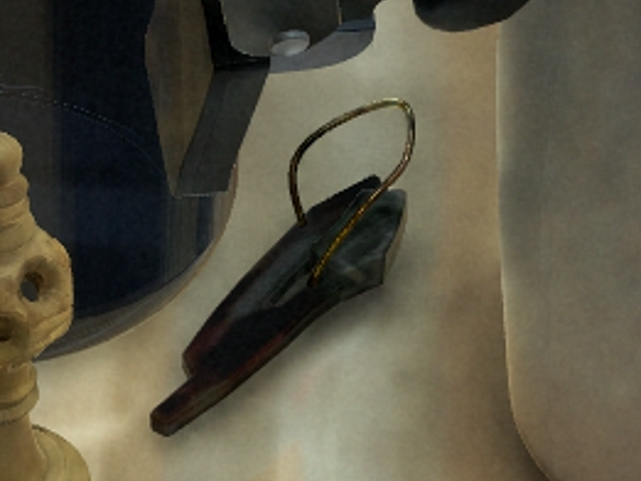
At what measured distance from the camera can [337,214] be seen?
0.568 m

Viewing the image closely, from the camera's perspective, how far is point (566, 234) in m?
0.481

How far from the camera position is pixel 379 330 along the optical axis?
0.553 meters

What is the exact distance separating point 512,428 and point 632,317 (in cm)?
6.1

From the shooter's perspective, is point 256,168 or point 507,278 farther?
point 256,168

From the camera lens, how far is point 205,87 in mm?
375

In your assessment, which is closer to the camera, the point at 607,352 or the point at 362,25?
the point at 362,25

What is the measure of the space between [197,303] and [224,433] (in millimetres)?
33

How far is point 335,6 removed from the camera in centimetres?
35.9

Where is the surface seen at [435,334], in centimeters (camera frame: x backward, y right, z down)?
(-55.2, 1.9, 1.5)

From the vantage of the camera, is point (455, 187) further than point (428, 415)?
Yes

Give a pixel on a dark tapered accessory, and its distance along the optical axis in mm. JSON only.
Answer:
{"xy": [305, 268], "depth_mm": 557}

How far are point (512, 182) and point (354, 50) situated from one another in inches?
4.68

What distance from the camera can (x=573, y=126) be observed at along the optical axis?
0.468 metres

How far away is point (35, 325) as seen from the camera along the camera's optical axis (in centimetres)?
44.4

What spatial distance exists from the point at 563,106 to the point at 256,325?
93 mm

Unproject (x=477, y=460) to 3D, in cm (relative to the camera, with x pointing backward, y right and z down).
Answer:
(-52.8, 2.4, 3.4)

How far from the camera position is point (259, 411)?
0.535 m
